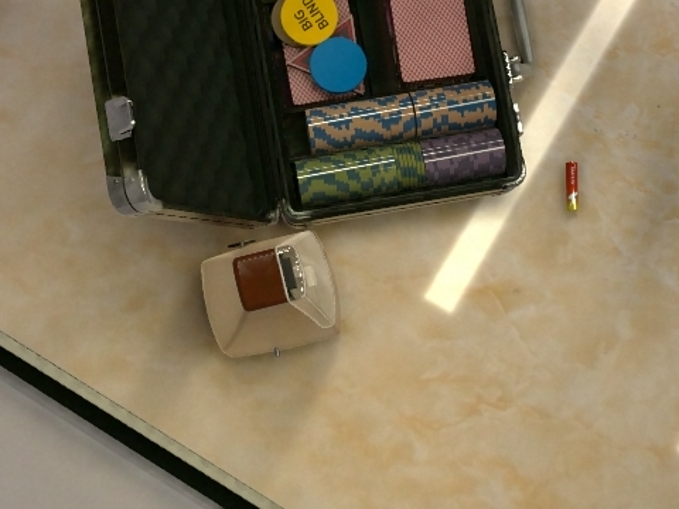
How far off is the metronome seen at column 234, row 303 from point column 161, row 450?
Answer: 285 millimeters
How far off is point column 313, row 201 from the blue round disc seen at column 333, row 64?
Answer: 121 millimeters
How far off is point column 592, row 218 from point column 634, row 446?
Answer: 200 millimeters
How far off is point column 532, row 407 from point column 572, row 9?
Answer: 358 millimeters
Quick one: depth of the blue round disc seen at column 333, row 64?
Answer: 774 millimeters
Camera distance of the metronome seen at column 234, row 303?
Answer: 614 millimeters
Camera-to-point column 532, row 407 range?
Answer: 781 millimeters
